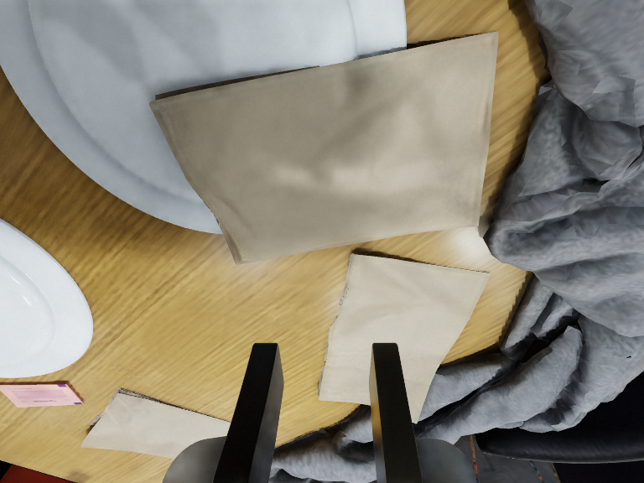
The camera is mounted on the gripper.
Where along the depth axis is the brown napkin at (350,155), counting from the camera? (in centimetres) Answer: The brown napkin at (350,155) sits 17.1cm from the camera.
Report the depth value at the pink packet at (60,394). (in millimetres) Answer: From the lens, the pink packet at (60,394) is about 305mm away.
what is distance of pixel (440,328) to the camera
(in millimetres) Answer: From the viewpoint of this photo, pixel (440,328) is 255mm away.
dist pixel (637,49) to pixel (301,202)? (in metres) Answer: The real-world distance between pixel (637,49) and pixel (301,202) is approximately 0.156m.
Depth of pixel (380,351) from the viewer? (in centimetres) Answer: The camera sees pixel (380,351) at a depth of 9.1cm.
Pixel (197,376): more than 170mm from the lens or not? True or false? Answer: True
